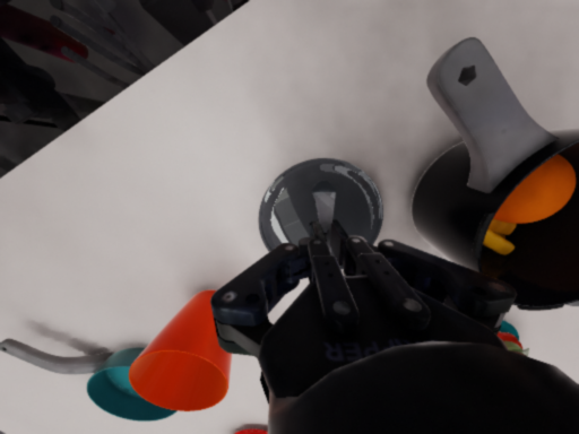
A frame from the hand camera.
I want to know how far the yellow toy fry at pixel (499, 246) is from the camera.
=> Approx. 165 millimeters
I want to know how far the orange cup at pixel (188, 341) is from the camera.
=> Approx. 153 millimeters
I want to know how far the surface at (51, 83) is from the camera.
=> Approx. 189 millimeters
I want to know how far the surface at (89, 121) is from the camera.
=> Approx. 161 millimeters
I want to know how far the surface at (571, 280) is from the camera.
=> Approx. 140 millimeters
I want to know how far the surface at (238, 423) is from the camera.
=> Approx. 324 millimeters
